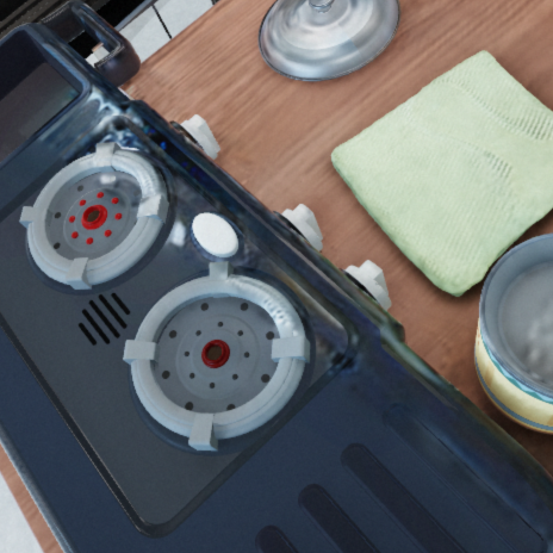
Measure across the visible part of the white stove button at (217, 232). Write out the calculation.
Actual size ≈ 1.7 cm
Opposite edges: (202, 247), (227, 223)
Size in pixels = √((227 - 202)² + (247 - 223)²) = 35 px
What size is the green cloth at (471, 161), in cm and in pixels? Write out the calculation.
Actual size ≈ 10.6 cm
Opposite edges: (386, 232), (541, 103)
Size in pixels = √((541 - 386)² + (232 - 103)²) = 202 px
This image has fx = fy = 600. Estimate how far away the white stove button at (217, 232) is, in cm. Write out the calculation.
Depth = focal length × actual size / size in pixels = 600 × 1.7 / 35 = 29.1 cm
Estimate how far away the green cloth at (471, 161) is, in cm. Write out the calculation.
Depth = focal length × actual size / size in pixels = 600 × 10.6 / 202 = 31.5 cm
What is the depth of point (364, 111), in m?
0.35
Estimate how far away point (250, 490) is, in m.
0.24
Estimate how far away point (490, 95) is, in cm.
32.6
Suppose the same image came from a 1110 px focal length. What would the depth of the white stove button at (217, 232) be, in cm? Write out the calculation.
Depth = focal length × actual size / size in pixels = 1110 × 1.7 / 35 = 53.9 cm
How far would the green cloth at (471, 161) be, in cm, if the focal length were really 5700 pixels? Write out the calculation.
Depth = focal length × actual size / size in pixels = 5700 × 10.6 / 202 = 299.1 cm
